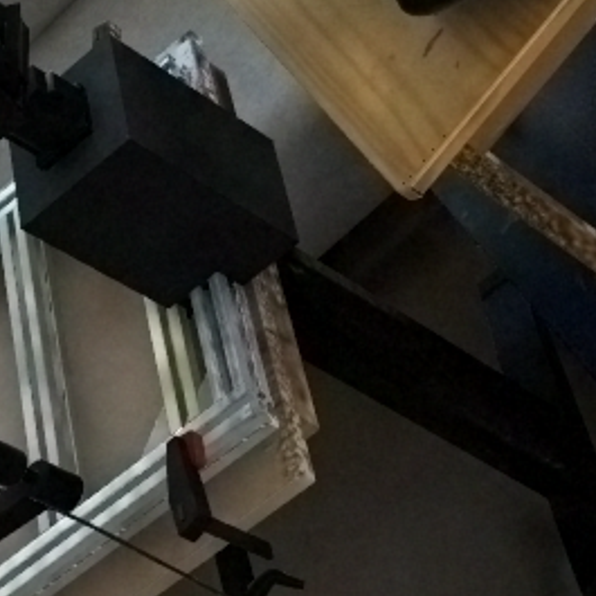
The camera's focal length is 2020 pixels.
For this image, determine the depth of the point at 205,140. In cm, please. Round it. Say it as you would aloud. one hundred eighty-eight centimetres
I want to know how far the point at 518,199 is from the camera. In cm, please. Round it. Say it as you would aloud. one hundred sixty centimetres
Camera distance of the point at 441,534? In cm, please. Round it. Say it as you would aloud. two hundred sixty centimetres
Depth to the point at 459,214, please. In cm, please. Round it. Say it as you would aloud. two hundred twenty-two centimetres
